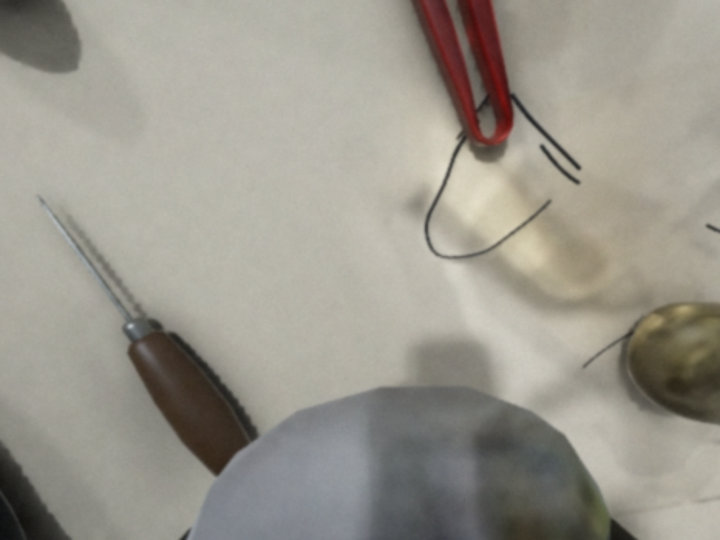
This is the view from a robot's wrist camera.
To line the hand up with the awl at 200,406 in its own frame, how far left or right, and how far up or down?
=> Move 76 mm left and 19 mm down.
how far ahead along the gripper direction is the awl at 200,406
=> Looks like 59 mm.
